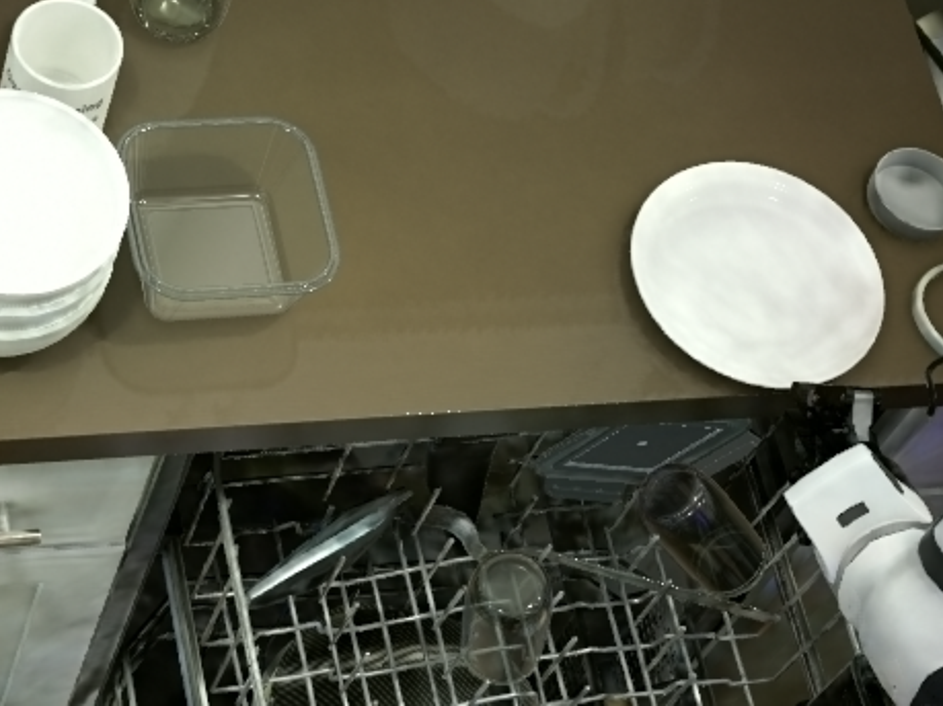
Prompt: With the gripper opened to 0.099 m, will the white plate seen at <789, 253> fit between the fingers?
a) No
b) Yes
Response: a

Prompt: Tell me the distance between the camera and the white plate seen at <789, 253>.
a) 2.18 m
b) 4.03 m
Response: a

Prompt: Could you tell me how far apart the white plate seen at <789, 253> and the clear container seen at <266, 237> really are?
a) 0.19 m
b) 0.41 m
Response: b

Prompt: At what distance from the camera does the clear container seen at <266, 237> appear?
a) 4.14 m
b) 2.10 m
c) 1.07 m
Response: b

